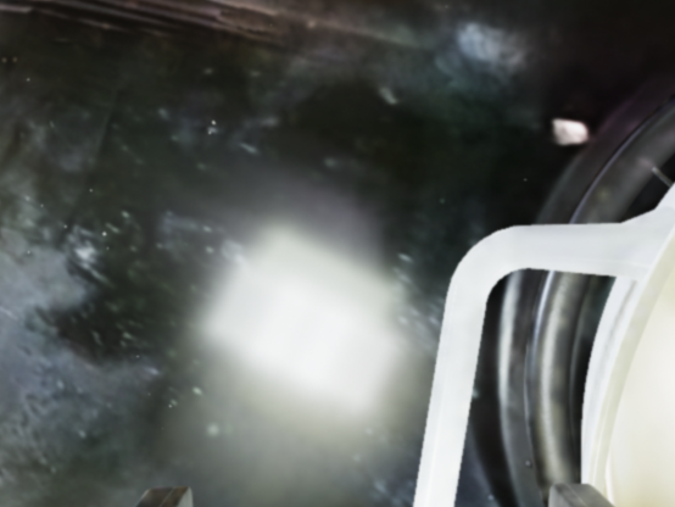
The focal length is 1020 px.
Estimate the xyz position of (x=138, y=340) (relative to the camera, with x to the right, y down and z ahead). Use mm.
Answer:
(-64, 28, 331)

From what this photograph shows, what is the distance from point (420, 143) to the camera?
0.314 metres

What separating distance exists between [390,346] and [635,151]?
0.095 m

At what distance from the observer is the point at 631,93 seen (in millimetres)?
305

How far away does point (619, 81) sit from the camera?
30.5 centimetres

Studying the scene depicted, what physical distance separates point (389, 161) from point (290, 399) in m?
0.081

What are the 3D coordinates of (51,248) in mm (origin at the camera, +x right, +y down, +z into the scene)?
(-93, -2, 334)

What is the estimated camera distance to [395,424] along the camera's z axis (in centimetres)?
32.1

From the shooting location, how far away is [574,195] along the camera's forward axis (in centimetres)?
30.9

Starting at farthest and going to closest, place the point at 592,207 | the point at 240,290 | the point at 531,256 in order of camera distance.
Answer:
1. the point at 240,290
2. the point at 592,207
3. the point at 531,256

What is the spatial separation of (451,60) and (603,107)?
0.048 metres

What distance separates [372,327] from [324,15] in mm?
98

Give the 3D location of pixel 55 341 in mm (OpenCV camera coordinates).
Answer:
(-92, 29, 336)

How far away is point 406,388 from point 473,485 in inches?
1.45

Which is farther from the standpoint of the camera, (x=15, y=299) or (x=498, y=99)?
(x=15, y=299)

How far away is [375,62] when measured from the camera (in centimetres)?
31.5

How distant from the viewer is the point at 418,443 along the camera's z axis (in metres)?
0.320

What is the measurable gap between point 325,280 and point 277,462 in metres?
0.061

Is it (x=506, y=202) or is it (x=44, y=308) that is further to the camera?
(x=44, y=308)

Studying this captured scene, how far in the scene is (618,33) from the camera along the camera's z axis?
304 millimetres

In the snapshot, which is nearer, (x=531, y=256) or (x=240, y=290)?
(x=531, y=256)

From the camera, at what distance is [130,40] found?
1.068 feet

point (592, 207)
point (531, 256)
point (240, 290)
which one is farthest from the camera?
point (240, 290)
